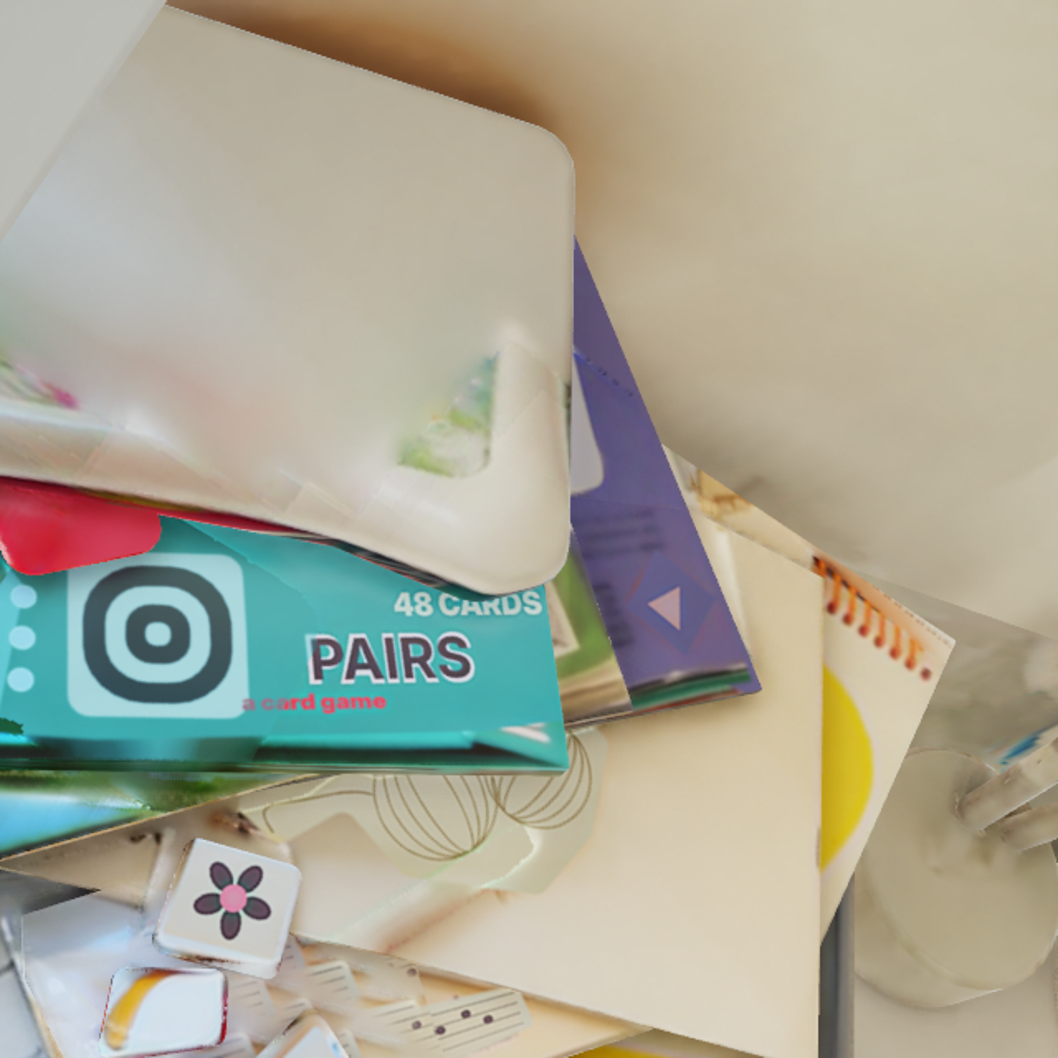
The camera's distance to the picture card at (232, 910) comes out to 67 centimetres.
From the red card at (37, 544) to the picture card at (232, 910) it is 11 centimetres.
From the image, the width of the picture card at (232, 910) is estimated at 3 centimetres.
